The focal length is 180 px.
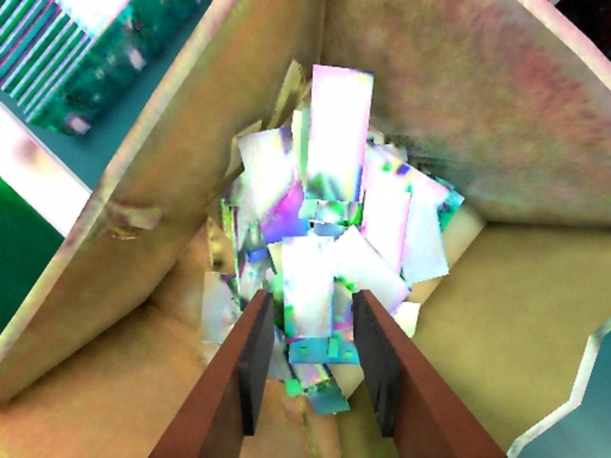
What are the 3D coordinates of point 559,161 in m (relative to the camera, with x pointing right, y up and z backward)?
(0.104, 0.028, -0.073)

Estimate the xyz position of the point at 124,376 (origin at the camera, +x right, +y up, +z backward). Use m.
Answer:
(-0.096, -0.078, -0.095)

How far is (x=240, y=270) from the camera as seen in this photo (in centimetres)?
9.5

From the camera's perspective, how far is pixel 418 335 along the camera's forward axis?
0.415 feet

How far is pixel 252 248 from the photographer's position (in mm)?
103

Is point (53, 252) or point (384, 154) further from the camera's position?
point (53, 252)

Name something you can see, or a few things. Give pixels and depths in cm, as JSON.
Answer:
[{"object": "loose board", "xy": [304, 309], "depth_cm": 9.8}]

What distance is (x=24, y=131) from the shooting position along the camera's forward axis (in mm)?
125

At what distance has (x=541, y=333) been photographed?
8.0 centimetres

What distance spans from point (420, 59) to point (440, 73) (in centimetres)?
1.0

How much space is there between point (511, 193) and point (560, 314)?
6.1cm

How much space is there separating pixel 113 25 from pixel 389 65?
15.1cm

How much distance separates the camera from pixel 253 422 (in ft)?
0.166

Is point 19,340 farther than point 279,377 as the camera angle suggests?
No

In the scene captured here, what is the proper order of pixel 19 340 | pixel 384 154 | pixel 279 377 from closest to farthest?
1. pixel 19 340
2. pixel 384 154
3. pixel 279 377

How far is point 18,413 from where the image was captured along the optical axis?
0.226ft

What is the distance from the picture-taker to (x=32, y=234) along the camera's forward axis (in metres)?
0.137

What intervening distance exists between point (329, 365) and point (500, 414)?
9.7 centimetres
